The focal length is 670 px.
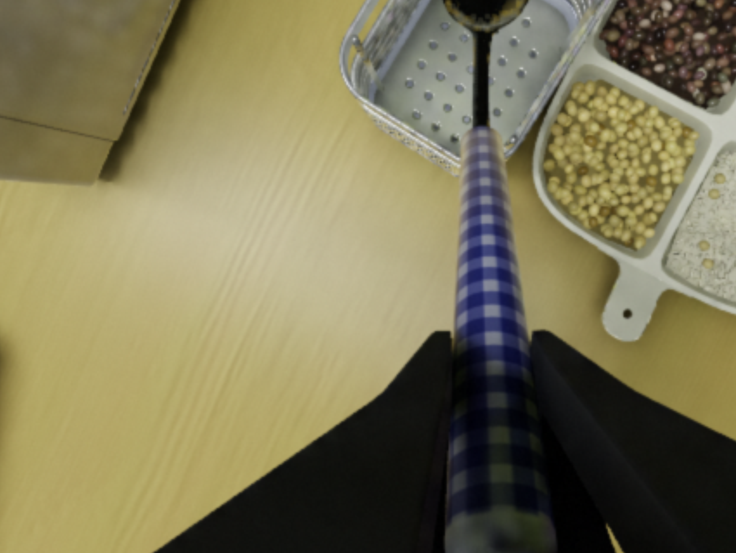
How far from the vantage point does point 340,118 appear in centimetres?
35.1

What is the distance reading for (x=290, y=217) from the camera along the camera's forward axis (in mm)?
358

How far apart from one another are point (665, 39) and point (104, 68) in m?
0.26

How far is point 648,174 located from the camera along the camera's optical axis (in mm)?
322

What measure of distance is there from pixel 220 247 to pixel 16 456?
159mm

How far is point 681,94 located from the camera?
31.6 centimetres

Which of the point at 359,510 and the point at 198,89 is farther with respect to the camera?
the point at 198,89

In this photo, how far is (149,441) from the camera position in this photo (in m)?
0.38

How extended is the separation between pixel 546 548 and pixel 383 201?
0.28 m

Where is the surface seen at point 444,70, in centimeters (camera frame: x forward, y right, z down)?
(33.1, 3.9, -10.3)

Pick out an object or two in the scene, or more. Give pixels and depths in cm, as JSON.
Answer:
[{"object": "silver wire basket", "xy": [529, 65], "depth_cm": 32.5}, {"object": "white divided plate", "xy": [638, 276], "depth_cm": 31.9}]

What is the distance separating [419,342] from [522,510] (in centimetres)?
27.1

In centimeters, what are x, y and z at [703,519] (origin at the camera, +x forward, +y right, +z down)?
(4.6, 2.4, 1.7)

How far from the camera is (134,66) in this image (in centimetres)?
32.7

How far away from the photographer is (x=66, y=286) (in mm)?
376

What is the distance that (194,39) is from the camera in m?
0.36

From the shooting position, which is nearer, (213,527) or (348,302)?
(213,527)
